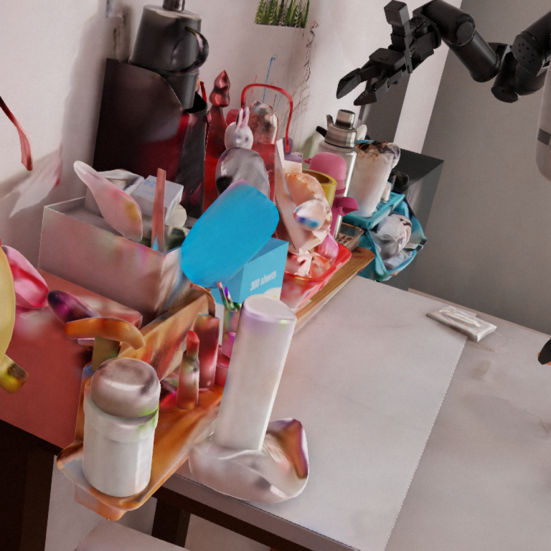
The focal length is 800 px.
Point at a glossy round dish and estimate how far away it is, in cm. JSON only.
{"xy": [288, 461], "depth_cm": 97.1}
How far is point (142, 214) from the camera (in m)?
1.049
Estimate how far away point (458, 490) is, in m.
1.031
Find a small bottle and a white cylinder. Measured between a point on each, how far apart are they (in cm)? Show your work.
Small bottle: pixel (190, 394), depth ≈ 98.7 cm
White cylinder: pixel (272, 321), depth ≈ 86.2 cm
Offset across the image ≈ 14.1 cm
Depth offset = 98.7 - 86.2 = 12.5 cm
Total distance = √(offset across the image² + depth offset²) = √(14.1² + 12.5²) = 18.8 cm
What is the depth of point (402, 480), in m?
1.026
